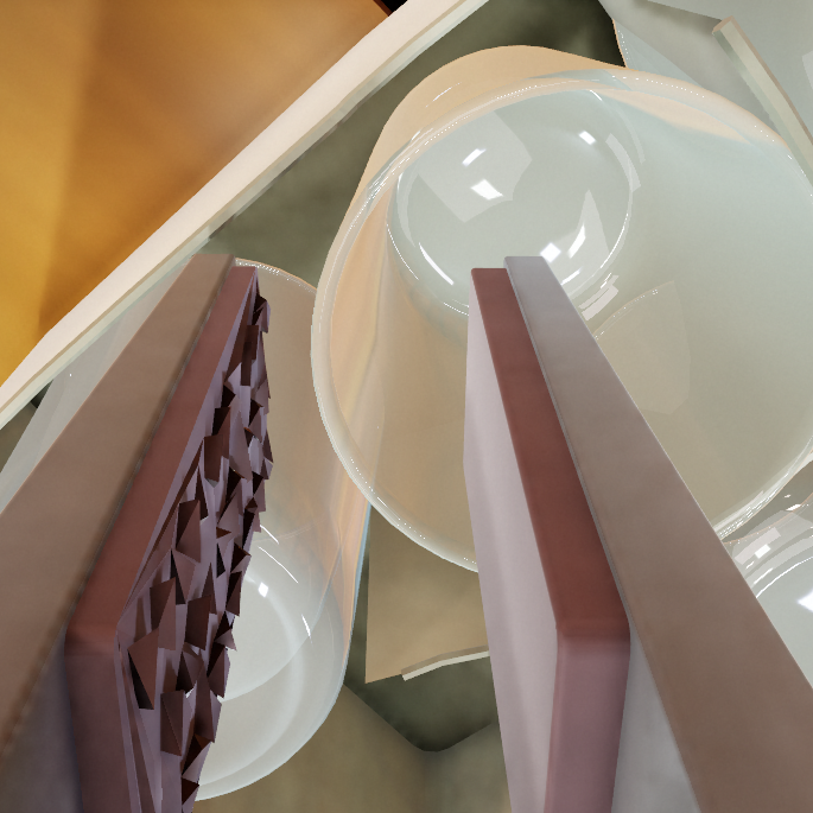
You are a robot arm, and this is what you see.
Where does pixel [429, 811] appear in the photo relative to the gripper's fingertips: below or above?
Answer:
Below
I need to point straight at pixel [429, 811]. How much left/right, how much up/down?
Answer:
0.6 cm right and 10.3 cm down
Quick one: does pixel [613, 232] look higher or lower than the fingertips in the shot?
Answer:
Higher
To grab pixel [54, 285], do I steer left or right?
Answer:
Left
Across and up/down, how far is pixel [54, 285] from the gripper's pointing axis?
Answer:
4.9 cm left and 1.3 cm down
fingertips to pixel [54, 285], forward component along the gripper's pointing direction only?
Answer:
7.0 cm
